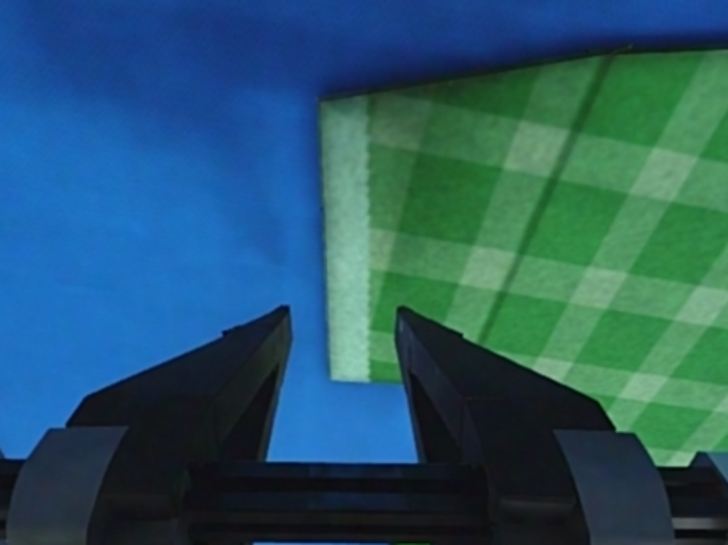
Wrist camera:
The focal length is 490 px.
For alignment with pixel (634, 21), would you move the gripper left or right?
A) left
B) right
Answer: B
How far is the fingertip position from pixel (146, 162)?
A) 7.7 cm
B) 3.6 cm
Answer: A
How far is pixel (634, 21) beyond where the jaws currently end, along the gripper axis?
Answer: 1.7 cm.
